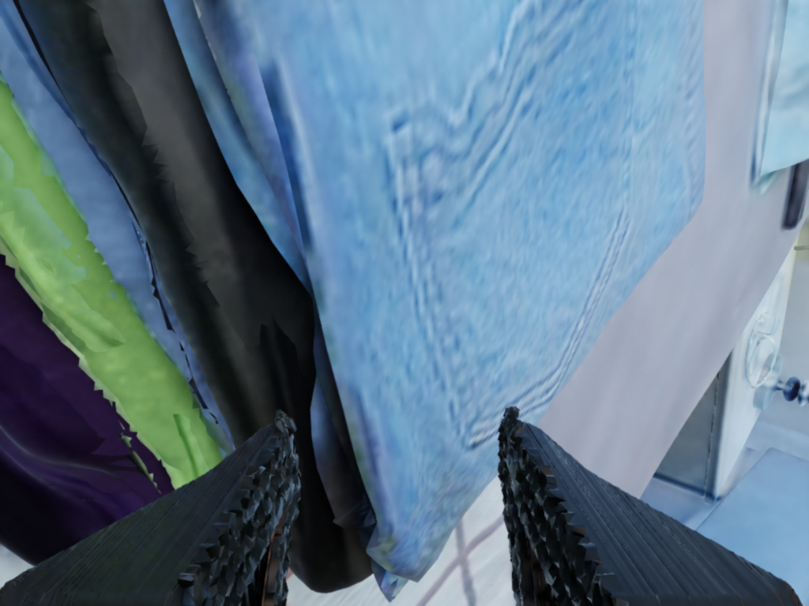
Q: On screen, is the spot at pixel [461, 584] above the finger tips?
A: no
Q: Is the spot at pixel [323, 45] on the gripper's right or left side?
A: left
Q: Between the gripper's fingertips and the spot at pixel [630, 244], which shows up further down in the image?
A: the gripper's fingertips
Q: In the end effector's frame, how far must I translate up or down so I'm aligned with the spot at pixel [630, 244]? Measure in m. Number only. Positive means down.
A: 0.046
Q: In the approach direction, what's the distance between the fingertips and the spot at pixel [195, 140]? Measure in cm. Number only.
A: 5.2
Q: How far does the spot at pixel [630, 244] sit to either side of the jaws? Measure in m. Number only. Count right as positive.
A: 0.091
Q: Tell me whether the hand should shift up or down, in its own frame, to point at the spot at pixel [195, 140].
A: up
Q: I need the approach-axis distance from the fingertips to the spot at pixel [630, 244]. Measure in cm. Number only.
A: 19.3
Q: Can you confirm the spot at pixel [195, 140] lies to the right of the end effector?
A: no
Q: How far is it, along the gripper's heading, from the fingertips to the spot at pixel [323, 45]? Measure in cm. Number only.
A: 4.8
